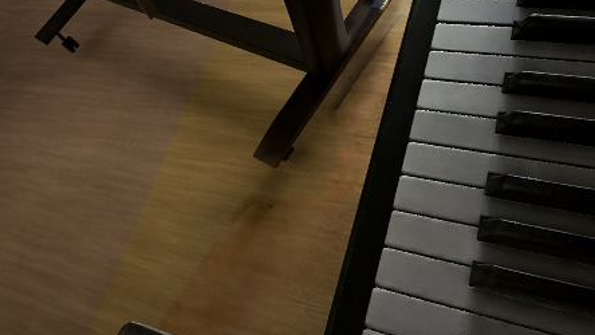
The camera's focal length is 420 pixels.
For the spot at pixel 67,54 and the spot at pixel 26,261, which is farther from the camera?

The spot at pixel 67,54

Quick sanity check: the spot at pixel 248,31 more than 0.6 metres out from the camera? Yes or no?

Yes

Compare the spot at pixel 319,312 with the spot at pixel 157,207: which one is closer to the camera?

The spot at pixel 319,312

